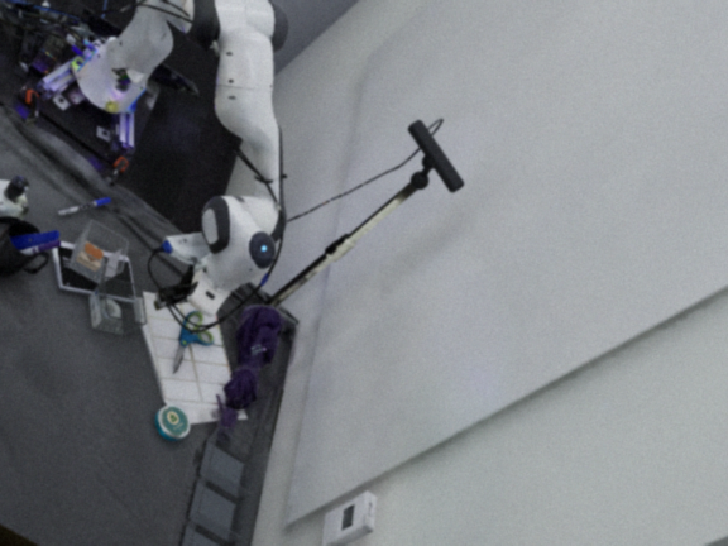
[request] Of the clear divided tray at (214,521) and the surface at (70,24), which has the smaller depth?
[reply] the clear divided tray at (214,521)
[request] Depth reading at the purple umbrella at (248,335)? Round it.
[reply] 2.6 metres
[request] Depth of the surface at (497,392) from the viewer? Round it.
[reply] 2.0 metres
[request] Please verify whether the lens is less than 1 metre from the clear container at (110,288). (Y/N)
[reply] N
